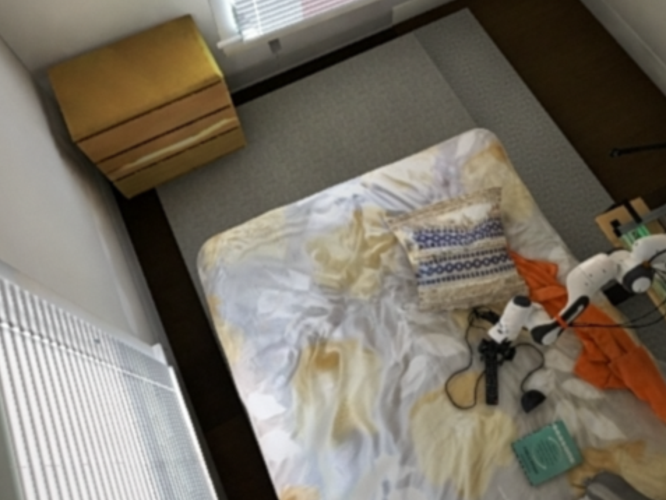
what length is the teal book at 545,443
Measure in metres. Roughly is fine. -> 0.2
